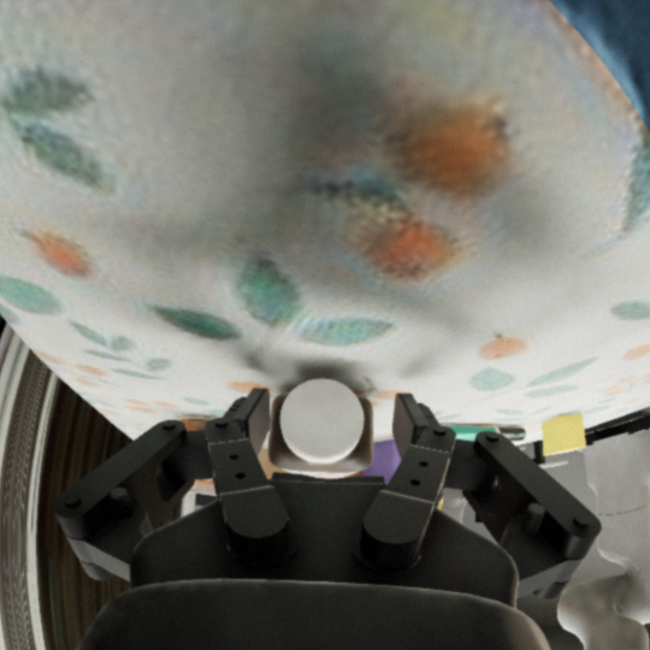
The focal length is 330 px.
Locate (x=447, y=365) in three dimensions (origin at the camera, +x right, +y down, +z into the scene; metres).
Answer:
(0.055, 0.018, 0.140)

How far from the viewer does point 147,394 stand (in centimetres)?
21.0

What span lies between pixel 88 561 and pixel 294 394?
0.104 m

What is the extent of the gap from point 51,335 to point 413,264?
0.161 m

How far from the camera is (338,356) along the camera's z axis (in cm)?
13.6

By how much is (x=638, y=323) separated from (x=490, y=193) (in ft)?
0.347

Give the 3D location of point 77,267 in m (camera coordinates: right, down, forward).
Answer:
(-0.075, -0.018, 0.080)

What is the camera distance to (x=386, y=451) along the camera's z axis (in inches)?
13.00

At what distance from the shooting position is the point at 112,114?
1.62 inches

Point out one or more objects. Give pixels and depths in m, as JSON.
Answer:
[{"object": "yellow cube", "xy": [563, 427], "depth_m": 0.246}]

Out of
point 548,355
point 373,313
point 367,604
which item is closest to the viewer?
point 367,604

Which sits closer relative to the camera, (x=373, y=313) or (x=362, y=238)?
(x=362, y=238)

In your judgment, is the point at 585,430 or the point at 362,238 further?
the point at 585,430

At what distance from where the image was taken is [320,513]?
0.068 metres

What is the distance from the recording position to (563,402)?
209 mm

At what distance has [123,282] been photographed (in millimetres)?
88

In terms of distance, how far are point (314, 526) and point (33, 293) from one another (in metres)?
0.123

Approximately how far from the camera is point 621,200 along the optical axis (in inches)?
1.88
